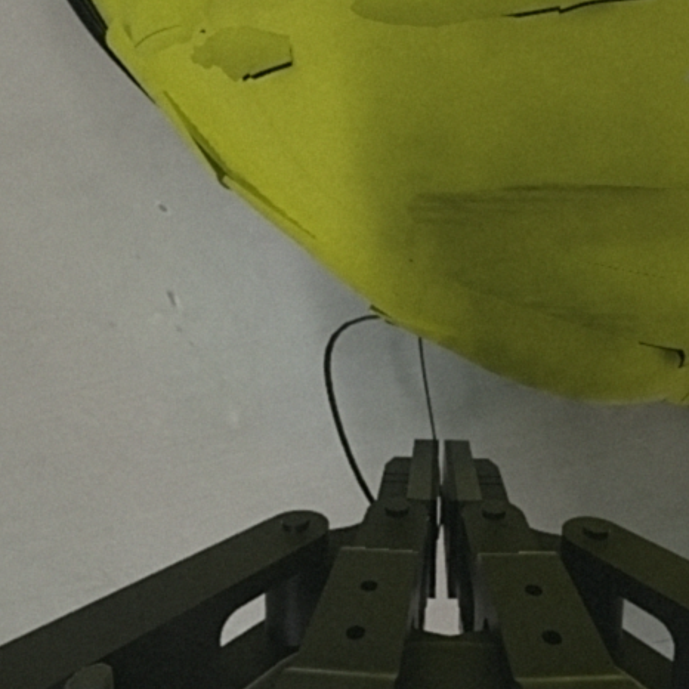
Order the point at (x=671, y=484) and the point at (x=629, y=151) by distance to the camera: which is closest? the point at (x=629, y=151)
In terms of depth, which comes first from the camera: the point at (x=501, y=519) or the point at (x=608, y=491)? the point at (x=501, y=519)
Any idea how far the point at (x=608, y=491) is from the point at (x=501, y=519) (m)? 0.117 m
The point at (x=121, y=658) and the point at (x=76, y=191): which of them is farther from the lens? the point at (x=76, y=191)
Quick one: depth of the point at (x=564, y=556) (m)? 0.098 m
